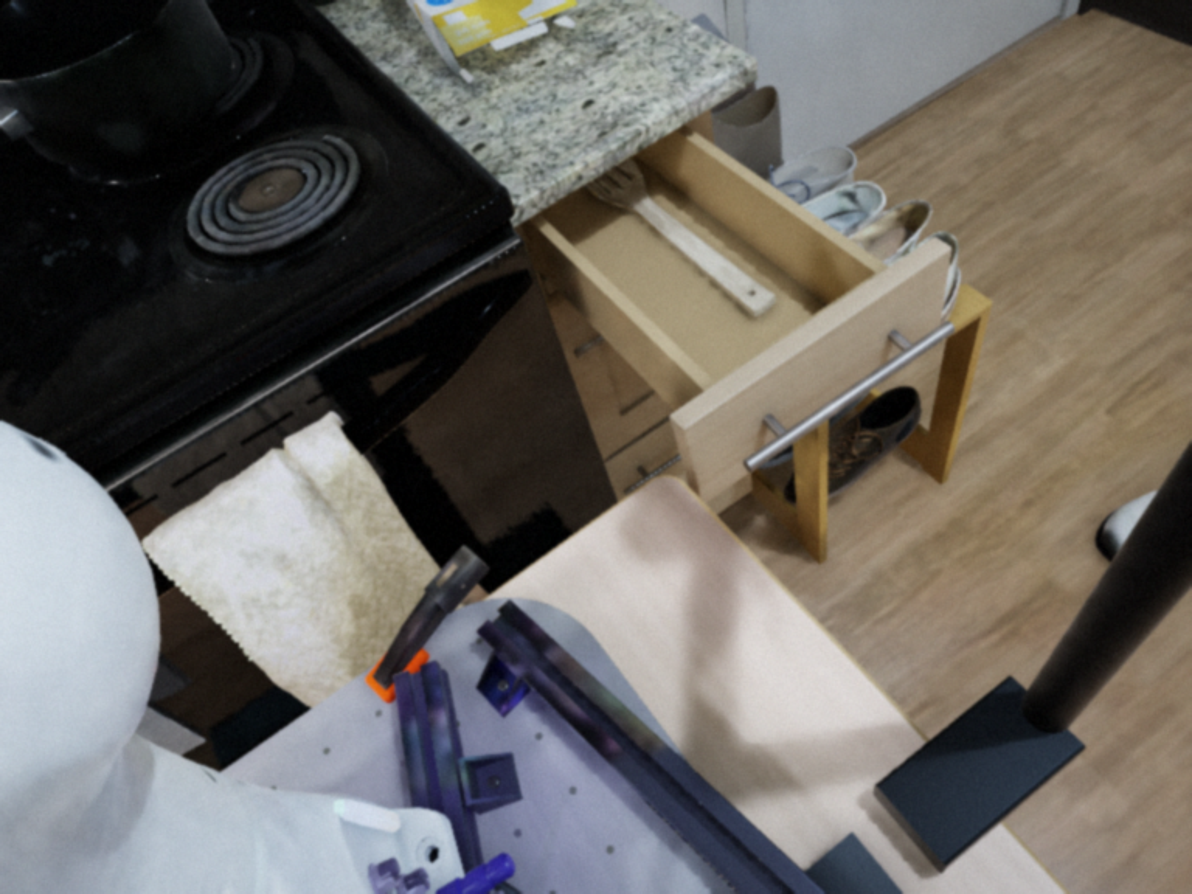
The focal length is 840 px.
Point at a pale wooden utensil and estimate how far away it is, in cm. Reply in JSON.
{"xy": [654, 214], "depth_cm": 84.3}
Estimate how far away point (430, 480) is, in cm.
78.8
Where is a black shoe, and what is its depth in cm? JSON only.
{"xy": [882, 422], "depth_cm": 139.2}
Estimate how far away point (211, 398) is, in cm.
60.7
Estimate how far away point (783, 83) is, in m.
1.690
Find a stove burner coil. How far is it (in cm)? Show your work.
Location: (281, 193)
Opposite edges: (188, 217), (358, 176)
Size in the image = √((358 − 188)² + (217 − 176)²) = 175 px
True size ≈ 14.5 cm
Depth = focal length × true size / size in the image = 840 × 14.5 / 175 = 69.6 cm
